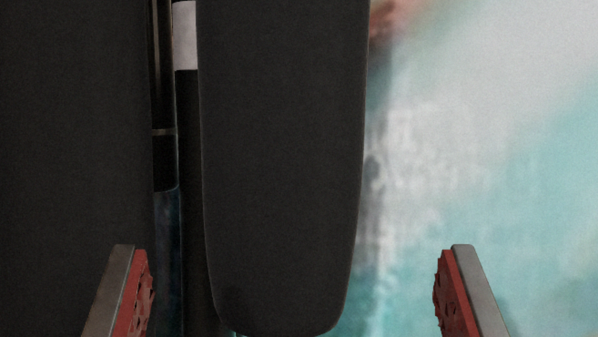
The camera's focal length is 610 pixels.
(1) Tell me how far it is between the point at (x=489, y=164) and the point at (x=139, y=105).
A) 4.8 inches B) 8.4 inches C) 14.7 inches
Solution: A
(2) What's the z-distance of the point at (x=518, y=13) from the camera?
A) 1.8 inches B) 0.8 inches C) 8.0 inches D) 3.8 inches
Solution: C
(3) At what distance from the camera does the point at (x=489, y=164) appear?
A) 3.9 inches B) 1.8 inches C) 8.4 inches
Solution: C
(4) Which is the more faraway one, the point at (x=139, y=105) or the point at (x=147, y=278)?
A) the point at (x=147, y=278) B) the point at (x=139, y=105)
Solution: B
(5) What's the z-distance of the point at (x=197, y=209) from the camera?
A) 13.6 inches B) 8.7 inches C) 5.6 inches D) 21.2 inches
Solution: B
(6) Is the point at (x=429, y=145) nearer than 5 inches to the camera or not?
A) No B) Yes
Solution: A
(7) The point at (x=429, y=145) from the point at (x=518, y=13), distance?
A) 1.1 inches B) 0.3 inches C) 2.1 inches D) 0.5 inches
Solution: C
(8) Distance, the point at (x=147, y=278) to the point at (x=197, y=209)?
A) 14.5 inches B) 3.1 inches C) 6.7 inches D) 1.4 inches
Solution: B
